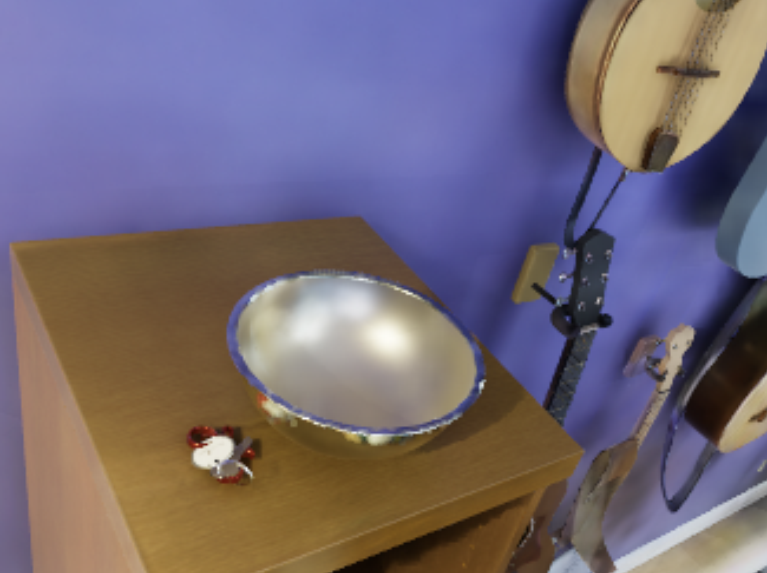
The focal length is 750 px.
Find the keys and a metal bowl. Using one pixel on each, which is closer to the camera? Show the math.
Keys: at (208, 456), depth ≈ 53.8 cm
Metal bowl: at (338, 369), depth ≈ 65.6 cm
Compare the depths: 53.8 < 65.6
Closer to the camera: keys
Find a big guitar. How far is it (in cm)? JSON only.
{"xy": [735, 402], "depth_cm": 159.6}
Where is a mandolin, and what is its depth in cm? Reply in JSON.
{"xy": [697, 10], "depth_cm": 86.5}
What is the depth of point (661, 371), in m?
1.50
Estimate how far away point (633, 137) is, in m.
0.94
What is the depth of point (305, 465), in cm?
56.5
